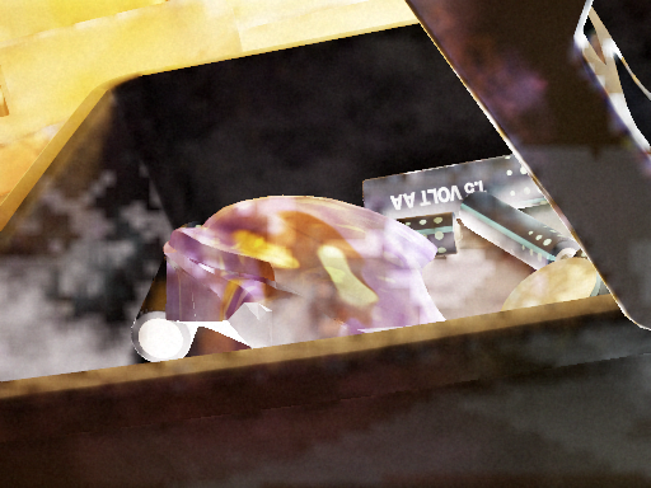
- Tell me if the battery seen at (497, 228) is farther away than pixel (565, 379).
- yep
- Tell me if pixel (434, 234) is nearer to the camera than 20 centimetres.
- nope
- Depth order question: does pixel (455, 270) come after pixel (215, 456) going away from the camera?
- yep
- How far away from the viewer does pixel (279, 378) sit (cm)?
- 20 centimetres
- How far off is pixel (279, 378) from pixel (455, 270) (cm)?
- 13 centimetres
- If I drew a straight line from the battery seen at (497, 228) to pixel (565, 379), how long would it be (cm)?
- 12 centimetres
